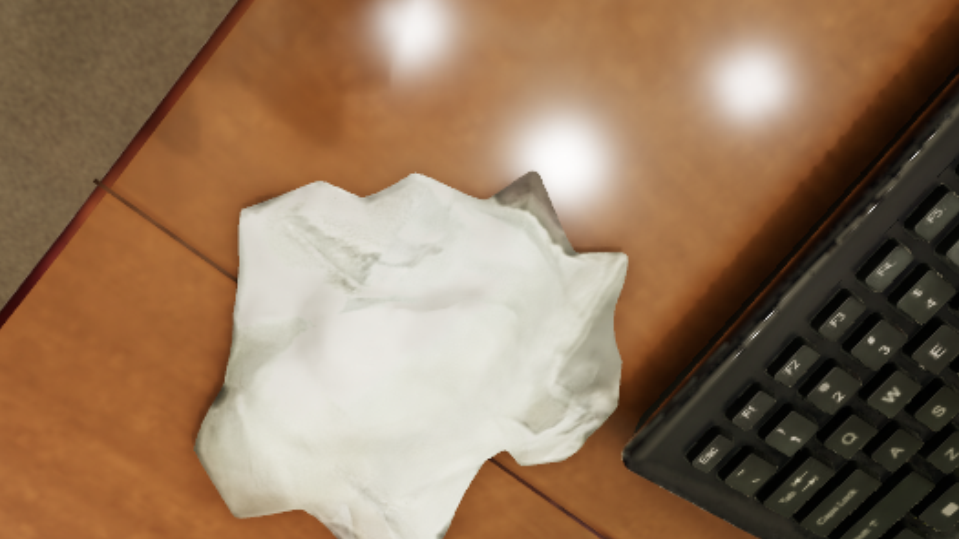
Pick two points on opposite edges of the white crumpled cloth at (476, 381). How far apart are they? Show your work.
Physical span ≈ 12.9 cm
Opposite edges: (232, 332), (614, 409)
Span in pixels = sqrt((614 - 232)^2 + (409 - 332)^2) = 390 px
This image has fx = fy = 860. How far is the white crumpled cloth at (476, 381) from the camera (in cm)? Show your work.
Distance = focal length * physical span / span in pixels = 860 * 12.9 / 390 = 28.4 cm
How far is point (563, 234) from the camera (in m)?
0.260
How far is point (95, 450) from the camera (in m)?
0.290
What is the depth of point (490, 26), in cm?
23.4
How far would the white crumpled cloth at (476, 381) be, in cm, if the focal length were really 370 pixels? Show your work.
Distance = focal length * physical span / span in pixels = 370 * 12.9 / 390 = 12.2 cm
